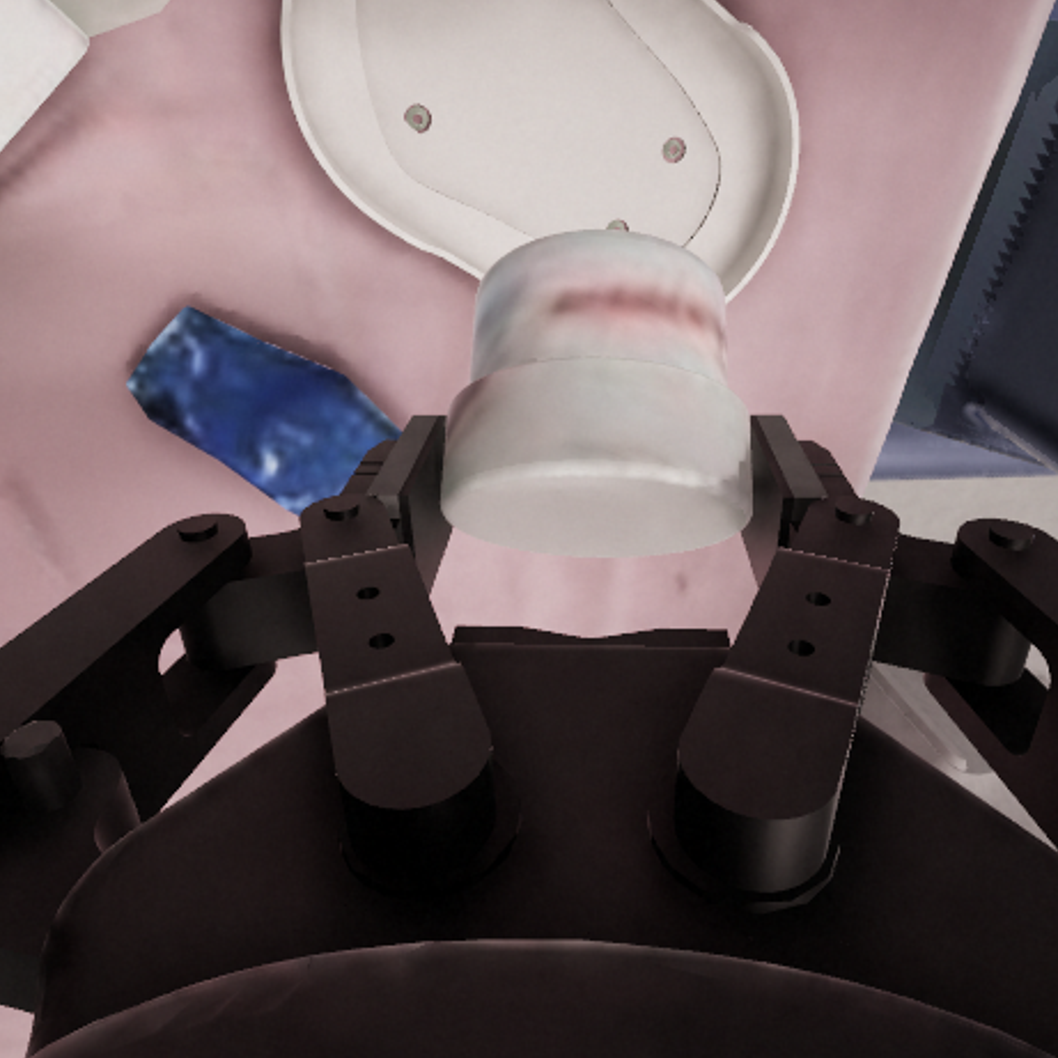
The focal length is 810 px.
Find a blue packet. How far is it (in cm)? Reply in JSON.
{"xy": [310, 407], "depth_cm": 27.5}
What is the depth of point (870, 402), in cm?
34.9
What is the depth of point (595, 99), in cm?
25.6
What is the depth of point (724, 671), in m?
0.070
